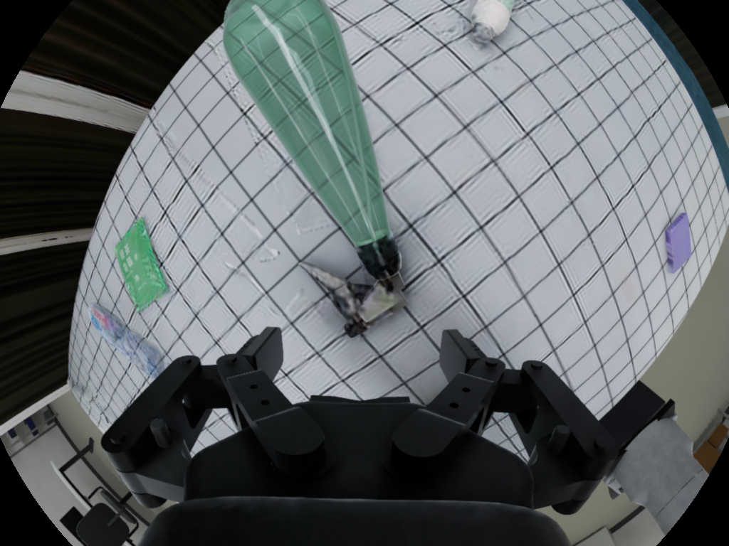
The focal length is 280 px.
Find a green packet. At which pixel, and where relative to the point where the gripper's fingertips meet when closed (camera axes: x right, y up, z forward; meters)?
(132, 267), offset (-0.297, 0.044, 0.121)

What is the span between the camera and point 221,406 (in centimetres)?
9.0

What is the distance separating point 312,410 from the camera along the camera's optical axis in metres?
0.071

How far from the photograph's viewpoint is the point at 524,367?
0.293ft

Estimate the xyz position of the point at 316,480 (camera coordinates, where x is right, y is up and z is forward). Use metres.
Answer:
(-0.010, -0.044, 0.046)

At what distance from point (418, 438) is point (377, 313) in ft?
0.575

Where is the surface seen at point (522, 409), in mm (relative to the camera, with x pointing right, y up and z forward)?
(62, -54, 87)

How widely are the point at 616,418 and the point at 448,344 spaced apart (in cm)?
49.8

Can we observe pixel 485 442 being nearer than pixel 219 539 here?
No

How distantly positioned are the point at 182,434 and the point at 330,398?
0.054 meters

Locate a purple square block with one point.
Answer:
[674, 234]

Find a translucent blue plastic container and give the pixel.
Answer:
(142,360)

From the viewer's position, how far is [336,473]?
4.9cm

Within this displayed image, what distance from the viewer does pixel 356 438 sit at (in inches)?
2.38

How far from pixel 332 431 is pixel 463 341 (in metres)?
0.079

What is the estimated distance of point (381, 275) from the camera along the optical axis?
8.25 inches

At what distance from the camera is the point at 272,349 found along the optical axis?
0.405 ft

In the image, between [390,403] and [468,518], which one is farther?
[390,403]

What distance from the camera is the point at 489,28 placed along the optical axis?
0.520 feet

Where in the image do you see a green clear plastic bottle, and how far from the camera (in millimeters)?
[307,98], 150 millimeters
